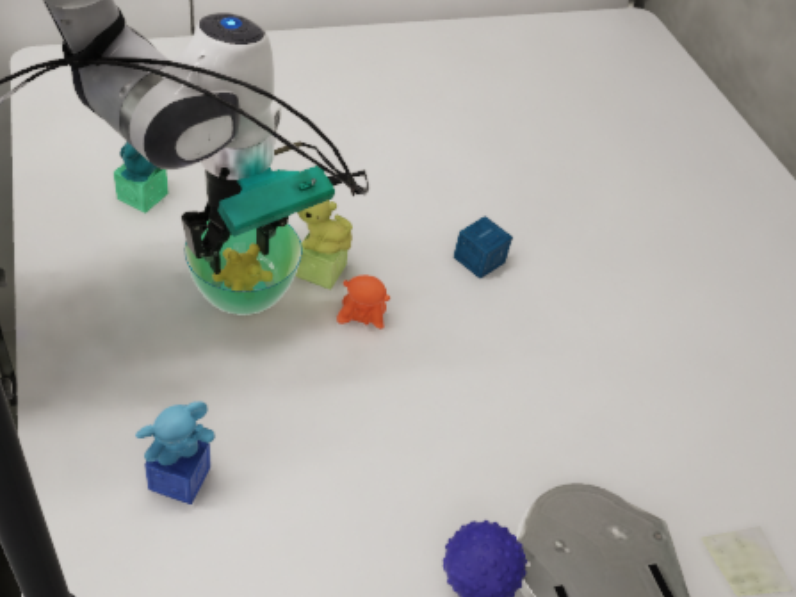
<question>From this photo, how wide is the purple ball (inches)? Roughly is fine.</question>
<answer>3 inches</answer>
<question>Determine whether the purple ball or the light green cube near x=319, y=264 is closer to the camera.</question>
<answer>the purple ball</answer>
